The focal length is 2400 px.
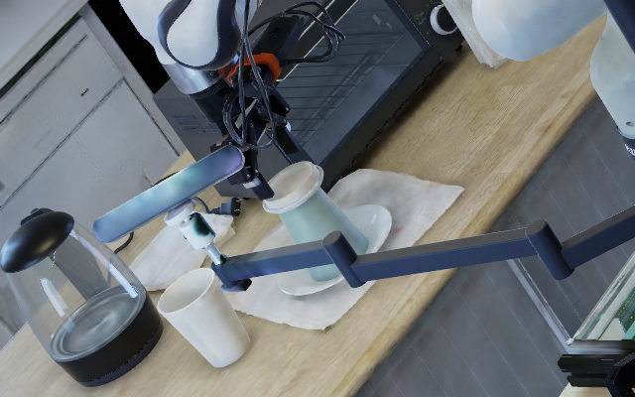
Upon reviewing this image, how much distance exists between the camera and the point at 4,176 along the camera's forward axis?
175.33 inches

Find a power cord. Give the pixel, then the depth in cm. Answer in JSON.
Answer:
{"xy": [235, 210], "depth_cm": 336.4}

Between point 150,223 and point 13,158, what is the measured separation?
100.8 cm

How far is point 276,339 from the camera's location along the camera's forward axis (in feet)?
9.92

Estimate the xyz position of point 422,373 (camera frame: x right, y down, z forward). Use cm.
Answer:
(13.0, 21.7, 296.4)

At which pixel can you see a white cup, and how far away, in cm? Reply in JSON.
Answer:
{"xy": [190, 299], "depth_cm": 306.4}

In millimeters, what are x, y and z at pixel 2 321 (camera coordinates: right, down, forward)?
(-587, 228, 4459)

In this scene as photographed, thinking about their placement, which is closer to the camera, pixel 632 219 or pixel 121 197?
pixel 632 219

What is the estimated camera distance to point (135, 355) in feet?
10.40

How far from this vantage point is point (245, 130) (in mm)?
2748

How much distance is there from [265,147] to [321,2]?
563mm

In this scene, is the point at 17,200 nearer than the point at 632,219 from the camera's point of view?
No

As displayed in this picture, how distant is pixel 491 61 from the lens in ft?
10.78

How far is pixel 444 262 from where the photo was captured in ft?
7.59

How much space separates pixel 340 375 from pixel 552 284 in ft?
1.21

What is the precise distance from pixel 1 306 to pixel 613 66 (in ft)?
6.90

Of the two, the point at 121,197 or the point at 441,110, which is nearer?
the point at 441,110

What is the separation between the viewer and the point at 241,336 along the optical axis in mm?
3036

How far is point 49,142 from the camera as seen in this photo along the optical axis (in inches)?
177.78
